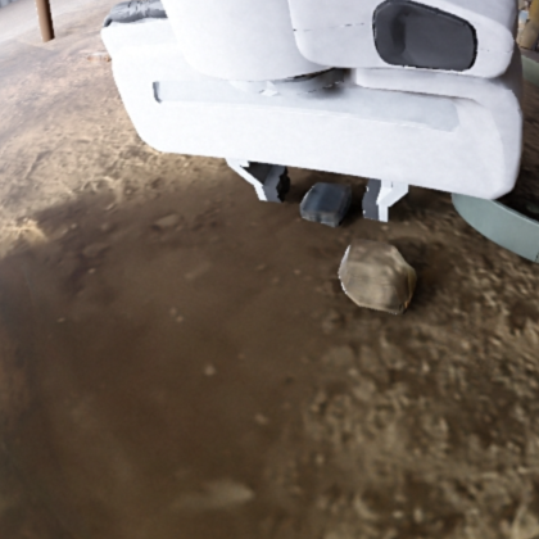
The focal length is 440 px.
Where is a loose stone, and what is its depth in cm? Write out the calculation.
Pixel: (384, 271)
Edges: (340, 266), (415, 286)
Apparent span = sqrt((415 - 340)^2 + (286 - 266)^2) = 78 px
Actual span ≈ 3.8 cm
Distance from the camera = focal length * actual span / apparent span = 440 * 3.8 / 78 = 21.4 cm
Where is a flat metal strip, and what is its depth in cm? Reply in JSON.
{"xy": [529, 240], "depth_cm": 21.3}
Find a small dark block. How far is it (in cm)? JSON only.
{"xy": [322, 202], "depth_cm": 25.4}
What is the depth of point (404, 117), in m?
0.17
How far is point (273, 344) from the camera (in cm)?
19.4
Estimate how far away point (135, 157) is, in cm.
33.1
